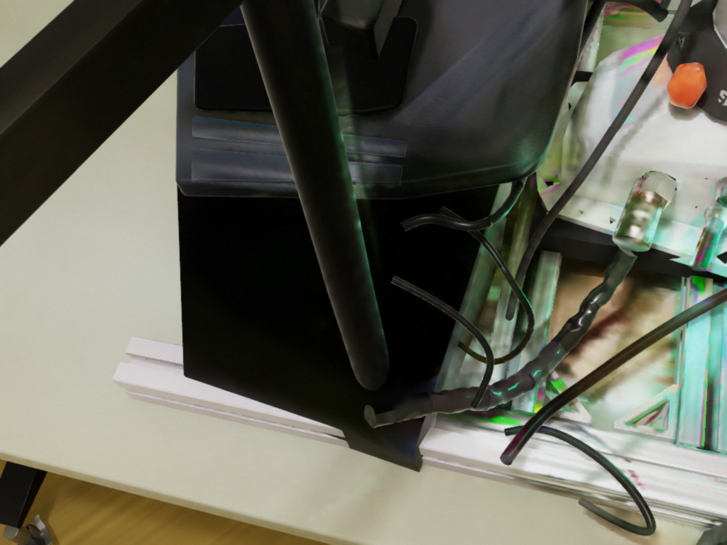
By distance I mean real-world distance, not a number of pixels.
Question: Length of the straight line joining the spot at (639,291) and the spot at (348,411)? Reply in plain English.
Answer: My estimate is 0.246 meters.

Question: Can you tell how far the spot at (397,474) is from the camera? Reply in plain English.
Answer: 0.526 meters.

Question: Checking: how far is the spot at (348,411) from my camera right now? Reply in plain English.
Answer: 0.495 meters from the camera.

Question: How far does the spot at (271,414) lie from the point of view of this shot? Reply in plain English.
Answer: It's roughly 0.525 meters from the lens.

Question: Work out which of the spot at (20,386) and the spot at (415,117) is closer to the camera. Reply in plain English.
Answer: It looks like the spot at (415,117) is nearer.

